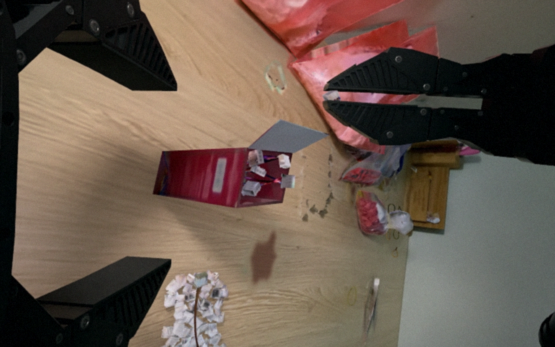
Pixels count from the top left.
- pixel x=543, y=108 distance along gripper axis: 31 mm
- claw tip to the wire connector seen at x=285, y=164 distance: 80 mm
- pixel x=350, y=16 fingertip range: 301 mm
- fingertips to pixel x=492, y=119 along approach axis: 56 mm
- L/R of pixel x=543, y=108 w.r.t. gripper: right
- claw alignment to pixel x=492, y=119: right: 226 mm; up: 41 mm
- Aim at pixel x=543, y=108 image vertical direction: up
